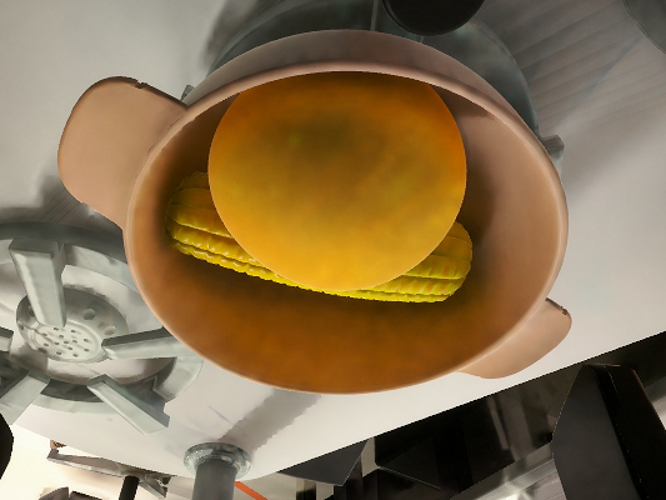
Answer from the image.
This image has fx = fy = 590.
Prompt: Is the spot at pixel (470, 223) further away from the camera than the spot at pixel (60, 384)?
Response: No.

Prompt: Is the spot at pixel (200, 385) further away from the camera than the play kitchen at (76, 334)?
Response: Yes.

Prompt: Is the spot at pixel (362, 95) further away from the camera than the spot at pixel (361, 361)?
Response: No.

